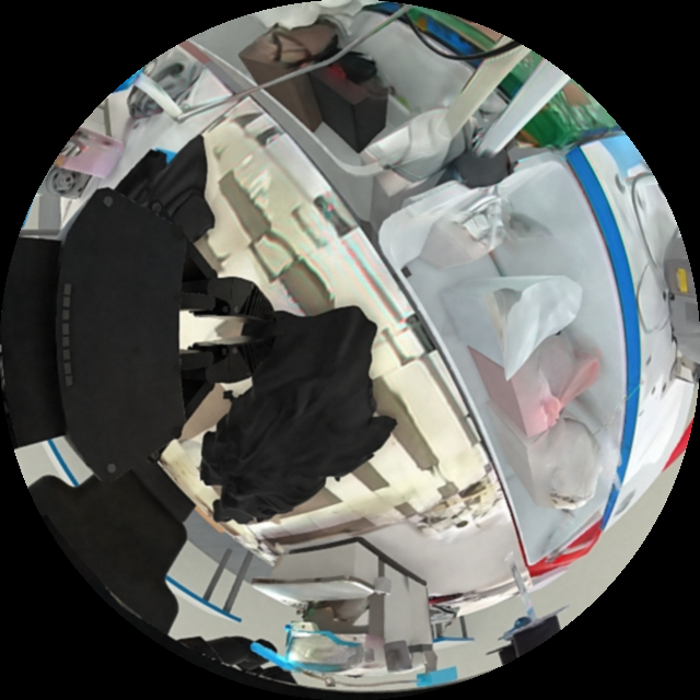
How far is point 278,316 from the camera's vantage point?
19.4 cm

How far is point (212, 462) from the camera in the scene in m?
0.254

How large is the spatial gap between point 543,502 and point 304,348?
76.7cm

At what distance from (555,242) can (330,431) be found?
1.669 ft

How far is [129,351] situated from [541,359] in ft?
1.884

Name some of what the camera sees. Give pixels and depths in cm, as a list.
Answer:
- white bag (537, 461): 40.1 cm
- black garment (326, 382): 20.2 cm
- plastic bag (521, 318): 27.8 cm

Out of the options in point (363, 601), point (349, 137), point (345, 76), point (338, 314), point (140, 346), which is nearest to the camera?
point (140, 346)

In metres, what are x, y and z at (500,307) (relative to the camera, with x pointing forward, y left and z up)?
(0.312, -0.227, 0.063)

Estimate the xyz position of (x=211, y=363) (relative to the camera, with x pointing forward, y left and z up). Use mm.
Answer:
(106, 68, -7)

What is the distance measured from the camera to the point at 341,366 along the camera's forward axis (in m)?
0.197

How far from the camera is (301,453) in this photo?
0.775ft

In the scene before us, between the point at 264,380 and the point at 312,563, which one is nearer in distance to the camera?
the point at 264,380

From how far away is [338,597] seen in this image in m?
0.236

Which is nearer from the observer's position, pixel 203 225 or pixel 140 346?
pixel 140 346

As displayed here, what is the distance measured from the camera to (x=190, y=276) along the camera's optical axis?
0.098 metres

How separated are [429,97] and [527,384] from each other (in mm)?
617

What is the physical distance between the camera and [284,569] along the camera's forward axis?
0.295 m

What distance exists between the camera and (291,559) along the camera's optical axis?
315 millimetres
